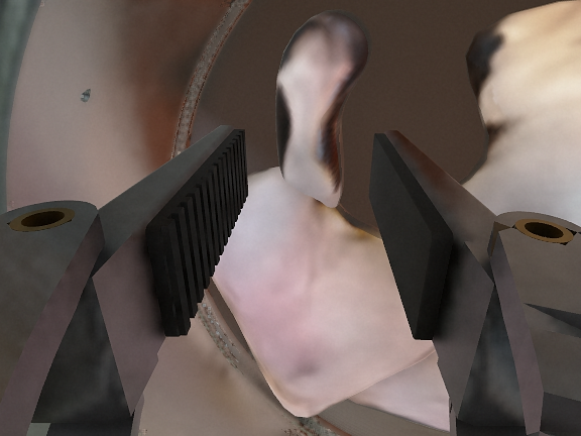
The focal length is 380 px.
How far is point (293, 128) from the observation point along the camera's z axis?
0.469ft

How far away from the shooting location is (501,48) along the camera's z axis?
11.1cm

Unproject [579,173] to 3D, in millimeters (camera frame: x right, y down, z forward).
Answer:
(92, -14, 113)

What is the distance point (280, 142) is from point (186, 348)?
11.8cm

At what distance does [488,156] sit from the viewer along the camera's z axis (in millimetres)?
134

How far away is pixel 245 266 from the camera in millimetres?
168

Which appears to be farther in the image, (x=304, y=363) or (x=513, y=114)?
(x=304, y=363)

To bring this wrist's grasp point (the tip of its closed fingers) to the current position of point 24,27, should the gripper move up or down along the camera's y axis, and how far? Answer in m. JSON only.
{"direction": "up", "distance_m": 0.019}

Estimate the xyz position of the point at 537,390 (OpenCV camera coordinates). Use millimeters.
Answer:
(16, 11, 23)

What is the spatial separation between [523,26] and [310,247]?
10.7 cm

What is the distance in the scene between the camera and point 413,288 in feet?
0.203

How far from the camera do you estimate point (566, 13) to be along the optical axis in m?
0.104

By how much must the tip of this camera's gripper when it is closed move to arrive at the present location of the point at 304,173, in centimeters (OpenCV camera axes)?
(0.0, -0.2, 3.7)

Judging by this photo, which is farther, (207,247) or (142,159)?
(142,159)

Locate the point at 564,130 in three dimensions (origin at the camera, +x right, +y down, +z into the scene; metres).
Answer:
(0.085, -0.027, 0.110)

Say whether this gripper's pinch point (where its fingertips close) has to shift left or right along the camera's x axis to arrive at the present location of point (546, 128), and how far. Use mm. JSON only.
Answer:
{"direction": "right", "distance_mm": 75}

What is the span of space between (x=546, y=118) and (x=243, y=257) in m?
0.125

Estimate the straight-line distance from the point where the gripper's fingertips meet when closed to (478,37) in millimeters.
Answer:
69

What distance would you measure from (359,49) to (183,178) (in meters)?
0.090

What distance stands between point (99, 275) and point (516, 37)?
12.7cm

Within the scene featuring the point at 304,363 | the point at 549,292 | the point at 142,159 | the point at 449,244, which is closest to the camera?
the point at 549,292

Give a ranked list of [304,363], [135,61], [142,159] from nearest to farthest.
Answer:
[135,61], [142,159], [304,363]

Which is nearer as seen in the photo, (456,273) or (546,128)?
(456,273)

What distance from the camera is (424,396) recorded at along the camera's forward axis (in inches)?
7.57

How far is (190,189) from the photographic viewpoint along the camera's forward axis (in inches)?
2.66

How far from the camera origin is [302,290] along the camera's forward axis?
164 mm

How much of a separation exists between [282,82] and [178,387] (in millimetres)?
150
